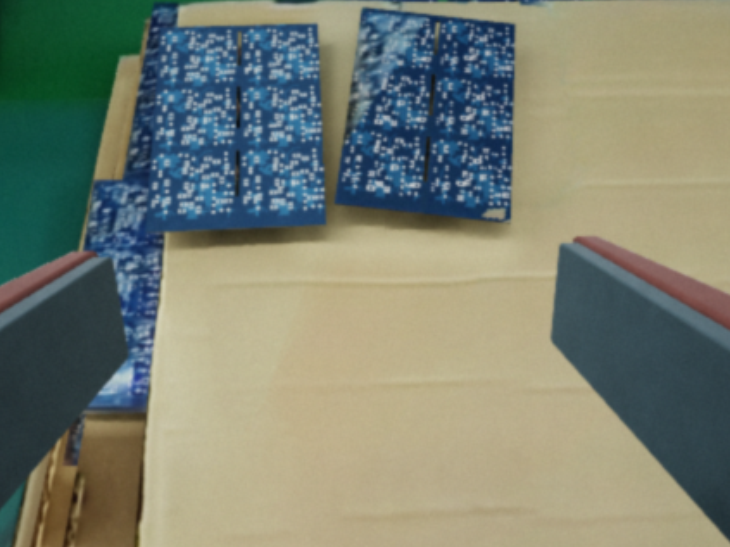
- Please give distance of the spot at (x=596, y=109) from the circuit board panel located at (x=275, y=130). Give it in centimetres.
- 20.3 centimeters
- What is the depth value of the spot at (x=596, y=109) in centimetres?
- 34.0 centimeters
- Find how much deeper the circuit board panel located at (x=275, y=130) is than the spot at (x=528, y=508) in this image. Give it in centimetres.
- 4.1 centimeters
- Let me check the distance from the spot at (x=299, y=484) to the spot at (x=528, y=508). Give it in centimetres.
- 11.5 centimeters
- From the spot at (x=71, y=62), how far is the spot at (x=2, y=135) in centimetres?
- 8.4 centimeters
